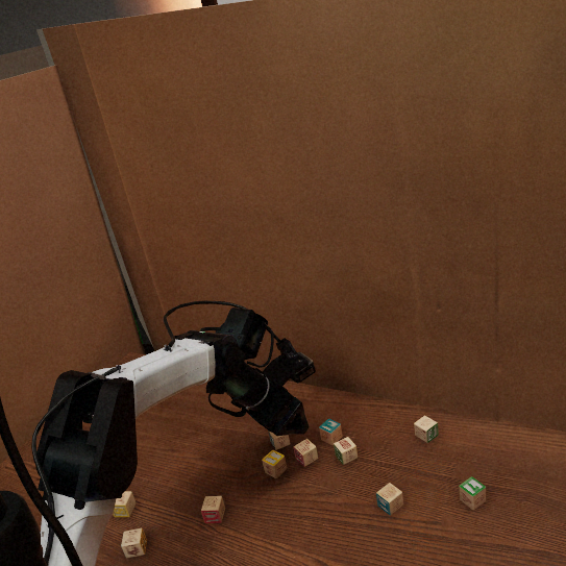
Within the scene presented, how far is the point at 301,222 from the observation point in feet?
3.710

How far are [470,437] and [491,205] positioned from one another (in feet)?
1.380

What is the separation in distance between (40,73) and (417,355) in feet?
3.008

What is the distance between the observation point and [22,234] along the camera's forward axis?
1.250 m

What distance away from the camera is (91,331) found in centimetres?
144.7

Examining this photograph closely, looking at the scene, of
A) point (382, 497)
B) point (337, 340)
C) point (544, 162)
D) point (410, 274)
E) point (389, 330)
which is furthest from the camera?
point (337, 340)

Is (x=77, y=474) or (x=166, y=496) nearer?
(x=77, y=474)

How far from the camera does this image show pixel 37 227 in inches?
50.37

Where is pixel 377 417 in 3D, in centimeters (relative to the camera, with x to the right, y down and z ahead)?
(18.1, 25.7, 117.6)

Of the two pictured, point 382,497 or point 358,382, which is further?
point 358,382

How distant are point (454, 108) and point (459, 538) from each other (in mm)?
633

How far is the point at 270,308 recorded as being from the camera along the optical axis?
1.284 m

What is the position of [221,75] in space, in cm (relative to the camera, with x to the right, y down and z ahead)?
(-10.6, -35.8, 107.3)

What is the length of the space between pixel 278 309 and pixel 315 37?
0.542 m

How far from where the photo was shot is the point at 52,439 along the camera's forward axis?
0.697 metres

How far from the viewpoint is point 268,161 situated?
43.52 inches

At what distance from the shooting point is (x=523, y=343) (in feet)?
3.345
